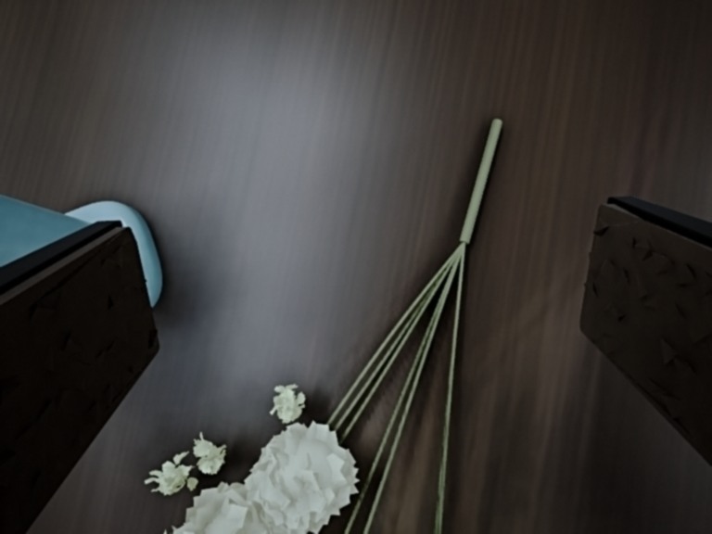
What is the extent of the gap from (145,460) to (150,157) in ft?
0.570

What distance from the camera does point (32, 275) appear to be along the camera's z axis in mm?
55

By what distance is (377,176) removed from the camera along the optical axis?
25.3 cm

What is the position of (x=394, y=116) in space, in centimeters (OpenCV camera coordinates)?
(2.2, -8.7, 25.6)

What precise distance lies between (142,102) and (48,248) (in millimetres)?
245

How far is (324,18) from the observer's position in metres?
0.266

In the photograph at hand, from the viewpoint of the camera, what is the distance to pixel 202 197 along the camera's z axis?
26.0 centimetres

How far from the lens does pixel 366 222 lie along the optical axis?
0.822 feet

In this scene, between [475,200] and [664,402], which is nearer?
[664,402]

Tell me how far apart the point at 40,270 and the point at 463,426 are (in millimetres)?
219

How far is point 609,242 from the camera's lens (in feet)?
0.239

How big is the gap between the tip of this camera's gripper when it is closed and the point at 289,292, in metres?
0.174

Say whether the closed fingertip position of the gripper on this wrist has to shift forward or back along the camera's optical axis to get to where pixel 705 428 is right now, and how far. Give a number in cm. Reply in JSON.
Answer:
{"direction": "back", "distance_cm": 2.6}

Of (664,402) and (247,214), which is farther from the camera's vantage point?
(247,214)

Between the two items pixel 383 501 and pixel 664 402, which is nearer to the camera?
pixel 664 402

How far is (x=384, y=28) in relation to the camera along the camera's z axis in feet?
0.861

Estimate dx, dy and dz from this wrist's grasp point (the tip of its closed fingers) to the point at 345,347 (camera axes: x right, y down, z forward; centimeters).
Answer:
(-0.8, 4.2, 16.3)

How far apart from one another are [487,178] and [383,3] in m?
0.123

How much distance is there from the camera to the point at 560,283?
23.8cm

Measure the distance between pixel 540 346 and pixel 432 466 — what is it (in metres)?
0.085

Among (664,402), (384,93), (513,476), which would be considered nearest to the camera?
(664,402)

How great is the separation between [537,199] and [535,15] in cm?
10.9

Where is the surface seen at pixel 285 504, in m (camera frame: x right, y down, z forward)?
(-0.029, 0.098, 0.184)

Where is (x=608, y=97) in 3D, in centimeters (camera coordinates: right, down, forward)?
(14.0, -9.4, 24.7)

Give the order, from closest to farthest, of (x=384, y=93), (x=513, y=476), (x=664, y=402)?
(x=664, y=402), (x=513, y=476), (x=384, y=93)

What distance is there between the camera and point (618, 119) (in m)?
0.245

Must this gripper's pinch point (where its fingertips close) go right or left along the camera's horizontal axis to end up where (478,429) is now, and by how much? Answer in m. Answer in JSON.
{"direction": "right", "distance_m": 0.062}
